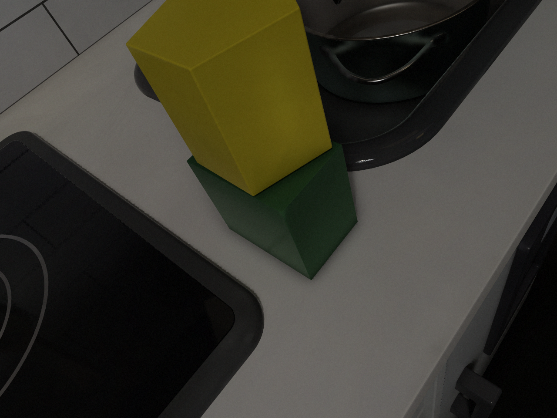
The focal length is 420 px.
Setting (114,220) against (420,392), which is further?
(114,220)

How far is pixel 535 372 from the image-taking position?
58.3 centimetres

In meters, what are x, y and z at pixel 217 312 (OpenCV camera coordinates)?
(-0.019, 0.032, 0.130)

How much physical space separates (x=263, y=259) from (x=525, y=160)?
0.302ft

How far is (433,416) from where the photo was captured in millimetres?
213

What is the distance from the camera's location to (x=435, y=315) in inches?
4.57

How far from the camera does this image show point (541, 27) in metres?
0.174

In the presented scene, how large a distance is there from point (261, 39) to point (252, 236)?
2.84 inches

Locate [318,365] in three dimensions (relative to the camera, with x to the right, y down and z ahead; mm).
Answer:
(11, 43, 116)

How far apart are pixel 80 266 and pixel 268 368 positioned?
0.272 ft

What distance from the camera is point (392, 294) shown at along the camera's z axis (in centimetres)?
12.3

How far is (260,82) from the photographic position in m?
0.088

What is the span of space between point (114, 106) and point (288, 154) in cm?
15.5

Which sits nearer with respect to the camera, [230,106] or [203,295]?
[230,106]

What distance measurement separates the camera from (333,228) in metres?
0.129

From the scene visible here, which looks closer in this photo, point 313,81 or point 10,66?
point 313,81

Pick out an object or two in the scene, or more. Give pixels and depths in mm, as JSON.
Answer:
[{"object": "yellow block", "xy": [253, 119], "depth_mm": 94}]

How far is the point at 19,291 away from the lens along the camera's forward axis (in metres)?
0.157
